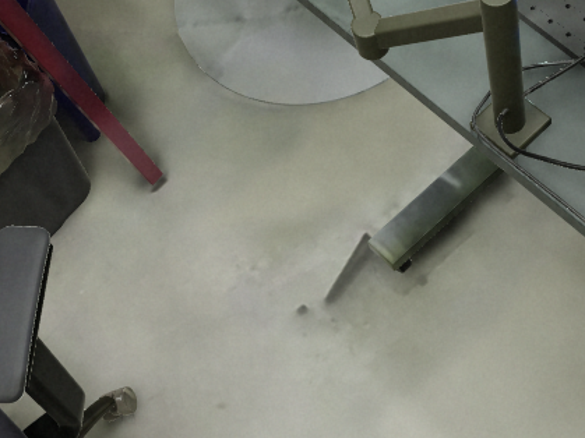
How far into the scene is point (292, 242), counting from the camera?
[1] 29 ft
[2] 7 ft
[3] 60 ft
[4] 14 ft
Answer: [2]
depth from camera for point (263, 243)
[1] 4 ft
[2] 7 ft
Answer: [2]
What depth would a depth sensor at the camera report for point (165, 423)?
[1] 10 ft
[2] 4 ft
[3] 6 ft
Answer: [3]
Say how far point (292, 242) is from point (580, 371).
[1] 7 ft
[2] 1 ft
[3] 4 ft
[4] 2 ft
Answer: [4]
